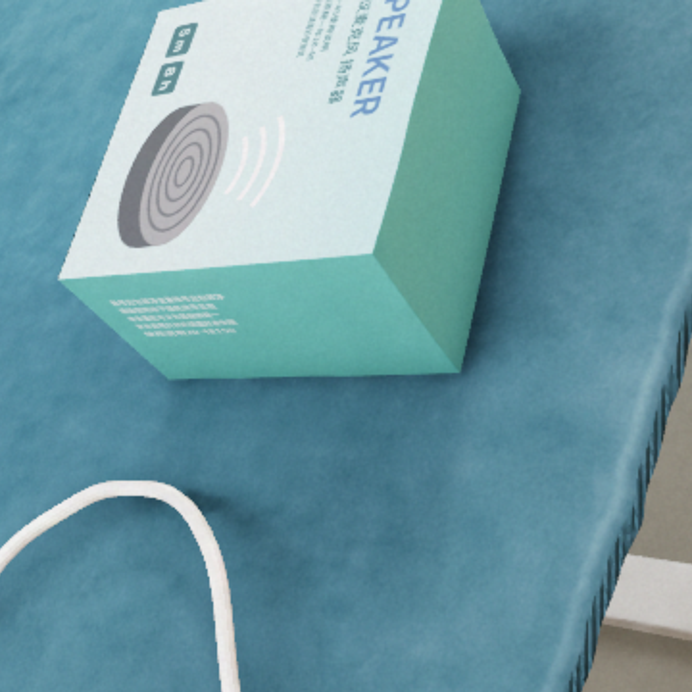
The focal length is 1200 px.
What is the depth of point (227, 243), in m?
0.50
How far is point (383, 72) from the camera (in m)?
0.51
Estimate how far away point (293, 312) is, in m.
0.52
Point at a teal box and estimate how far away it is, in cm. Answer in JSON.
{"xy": [387, 189], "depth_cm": 47.2}
